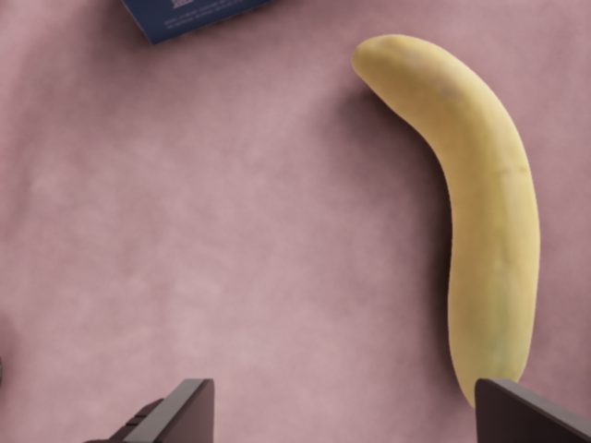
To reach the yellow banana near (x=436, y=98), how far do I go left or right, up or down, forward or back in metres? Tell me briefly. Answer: About 0.054 metres right, 0.118 metres up and 0.065 metres forward.
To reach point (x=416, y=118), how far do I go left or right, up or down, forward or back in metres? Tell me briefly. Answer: About 0.048 metres right, 0.113 metres up and 0.076 metres forward.
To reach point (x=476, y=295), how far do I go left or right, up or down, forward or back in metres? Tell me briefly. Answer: About 0.069 metres right, 0.026 metres up and 0.068 metres forward.
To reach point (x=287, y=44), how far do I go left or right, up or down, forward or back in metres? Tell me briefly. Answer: About 0.017 metres left, 0.166 metres up and 0.096 metres forward.
